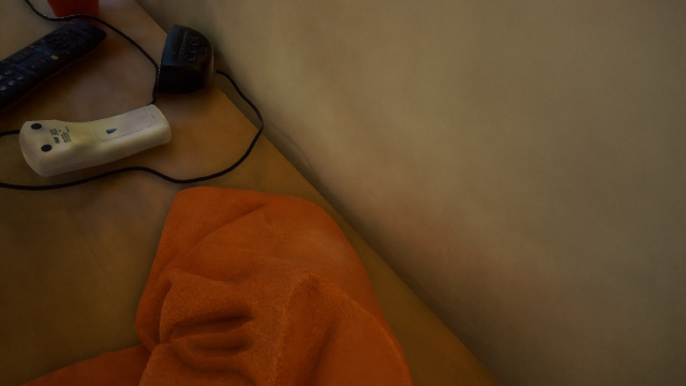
1. If you measured from the camera, would point column 189, row 329 or the white fan remote control seen at column 56, row 151 be closer?
Point column 189, row 329.
2. Of point column 50, row 271 and the black alarm clock seen at column 190, row 58, which one is farther from the camera?
The black alarm clock seen at column 190, row 58.
3. Let me know the depth of point column 415, row 72.
332 millimeters.
4. the depth at the black remote control seen at column 32, row 71?
487 millimeters.
5. Is point column 367, row 5 located more distant from the camera compared to the black cable seen at column 252, row 146? Reply YES or NO.
NO.
6. Where along the depth axis is point column 448, row 87, counting from the camera?
315 millimeters.
7. Tell me how far into the scene point column 478, row 60 sits, measured from the camera.
288 millimeters.
8. Depth to point column 45, row 48, please.
513 millimeters.
